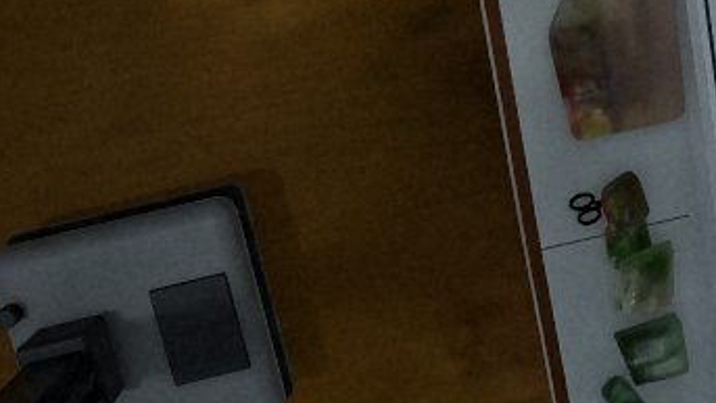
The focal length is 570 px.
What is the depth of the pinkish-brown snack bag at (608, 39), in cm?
114.9
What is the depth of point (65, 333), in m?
1.030
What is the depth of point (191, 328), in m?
1.105
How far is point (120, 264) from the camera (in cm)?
108.8
